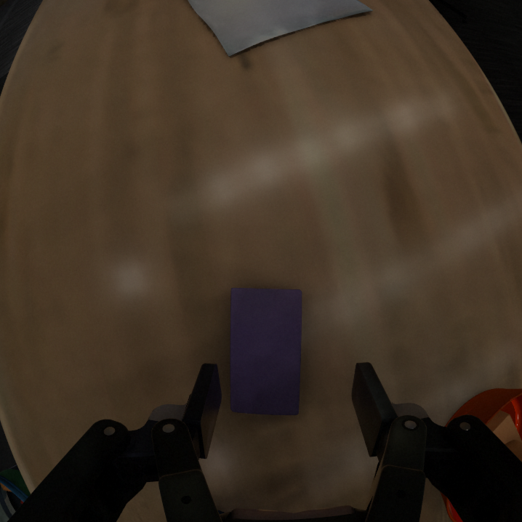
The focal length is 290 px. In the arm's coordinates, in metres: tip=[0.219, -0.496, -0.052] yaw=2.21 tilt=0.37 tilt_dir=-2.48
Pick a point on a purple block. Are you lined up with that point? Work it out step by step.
Purple block: at (267, 322)
Where the gripper would land: (285, 365)
Gap right in the picture ≈ -0.009 m
Gap up in the picture ≈ 0.023 m
Picture right, in the arm's axes = (cos(yaw), sin(yaw)) = (cos(2.21), sin(2.21)) = (-0.597, 0.803)
Picture up, in the arm's axes = (-sin(yaw), cos(yaw)) = (-0.803, -0.597)
Move = gap right × picture right + gap up × picture up = -0.009 × (-0.597, 0.803) + 0.023 × (-0.803, -0.597) = (-0.013, -0.021) m
Goal = tip + move = (0.219, -0.496) + (-0.013, -0.021) = (0.206, -0.517) m
Distance to move = √((-0.013)² + (-0.021)²) = 0.025 m
Lined up (within 0.02 m)? 0.025 ≥ 0.02, so no
